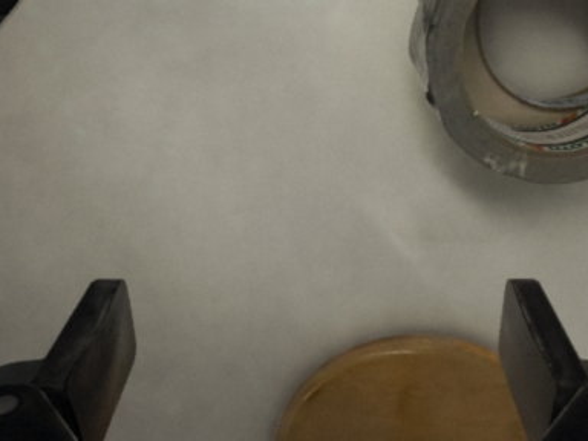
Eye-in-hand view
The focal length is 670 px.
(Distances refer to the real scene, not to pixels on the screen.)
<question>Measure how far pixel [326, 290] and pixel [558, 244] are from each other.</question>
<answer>around 0.123 m</answer>
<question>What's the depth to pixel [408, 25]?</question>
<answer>around 0.314 m</answer>
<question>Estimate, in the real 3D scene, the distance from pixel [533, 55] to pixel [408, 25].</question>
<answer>around 0.061 m</answer>
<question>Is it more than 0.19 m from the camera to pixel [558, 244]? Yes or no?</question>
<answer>yes</answer>
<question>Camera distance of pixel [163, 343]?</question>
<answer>around 0.381 m</answer>
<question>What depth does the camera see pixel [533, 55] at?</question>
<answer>around 0.313 m</answer>
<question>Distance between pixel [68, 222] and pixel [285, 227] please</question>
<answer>around 0.115 m</answer>
